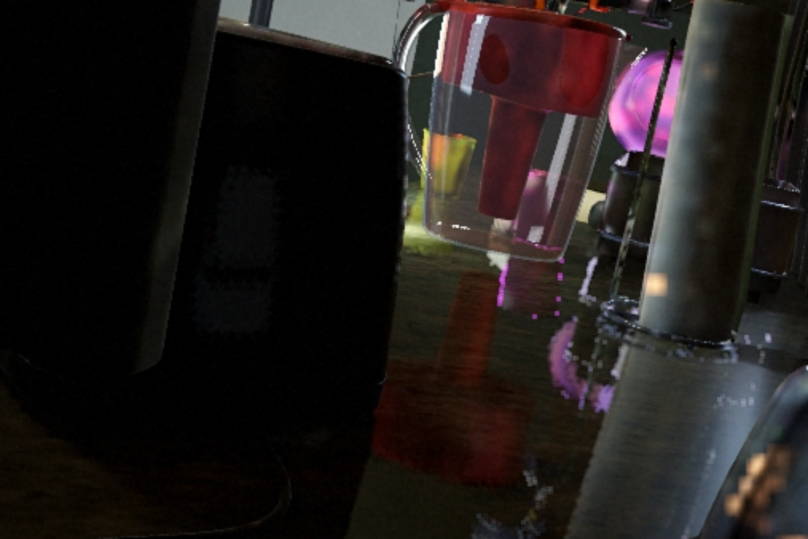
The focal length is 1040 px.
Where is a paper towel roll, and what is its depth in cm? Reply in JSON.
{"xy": [717, 114], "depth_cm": 86.1}
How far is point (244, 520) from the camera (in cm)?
40.8
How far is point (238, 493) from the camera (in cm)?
43.0
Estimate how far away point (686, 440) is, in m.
0.63
